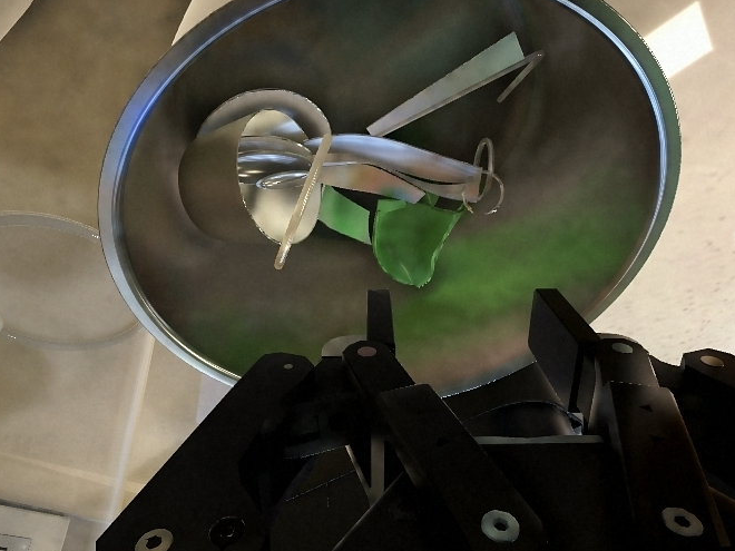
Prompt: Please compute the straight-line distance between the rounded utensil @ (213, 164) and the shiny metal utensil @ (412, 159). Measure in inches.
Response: 3.2 in.

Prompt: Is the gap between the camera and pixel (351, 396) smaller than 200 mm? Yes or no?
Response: Yes.

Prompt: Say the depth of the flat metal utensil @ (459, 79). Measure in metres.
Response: 0.194 m.

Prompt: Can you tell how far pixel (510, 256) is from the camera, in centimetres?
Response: 23.8 cm.

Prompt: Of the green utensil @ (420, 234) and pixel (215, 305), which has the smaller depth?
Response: Pixel (215, 305).

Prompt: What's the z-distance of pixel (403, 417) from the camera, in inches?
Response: 3.7 in.

